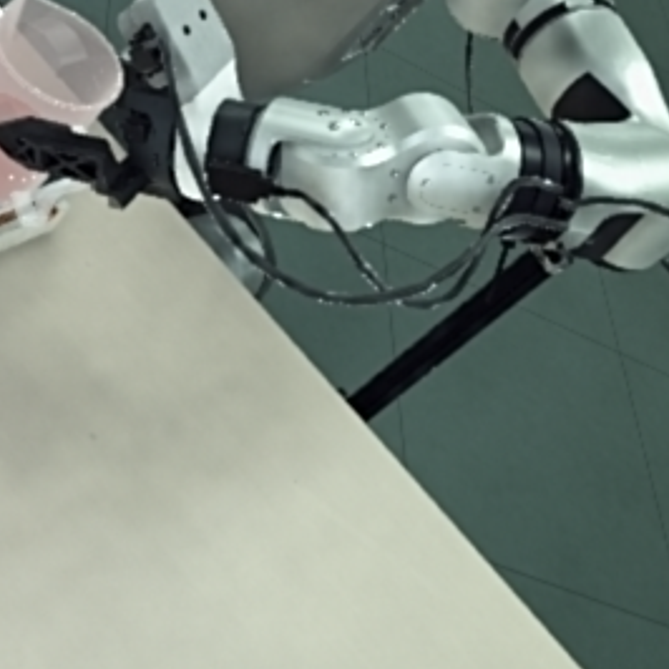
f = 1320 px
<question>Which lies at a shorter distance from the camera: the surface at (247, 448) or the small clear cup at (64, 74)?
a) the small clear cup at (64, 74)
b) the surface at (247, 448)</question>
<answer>a) the small clear cup at (64, 74)</answer>
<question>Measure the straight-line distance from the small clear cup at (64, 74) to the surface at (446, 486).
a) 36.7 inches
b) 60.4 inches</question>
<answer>b) 60.4 inches</answer>
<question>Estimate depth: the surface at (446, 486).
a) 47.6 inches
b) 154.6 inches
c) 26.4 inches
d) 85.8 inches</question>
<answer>d) 85.8 inches</answer>
